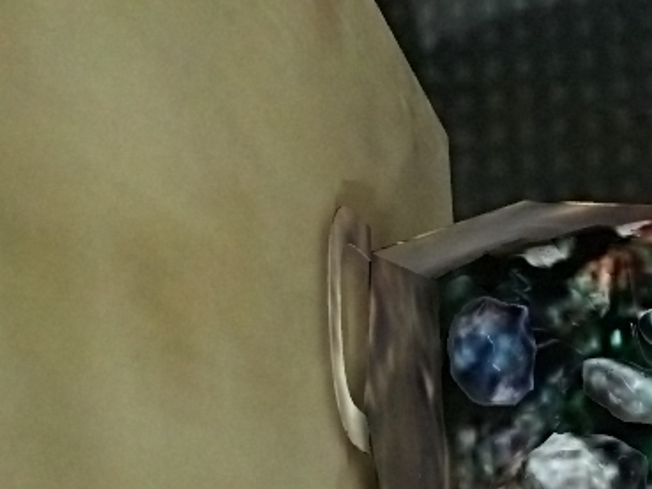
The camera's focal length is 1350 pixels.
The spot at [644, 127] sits 103.3 cm from the camera.
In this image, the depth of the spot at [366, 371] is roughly 66.2 cm.
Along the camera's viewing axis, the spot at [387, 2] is 111.1 cm out.
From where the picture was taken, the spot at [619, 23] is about 105.7 cm away.
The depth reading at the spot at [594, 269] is 81.5 cm.
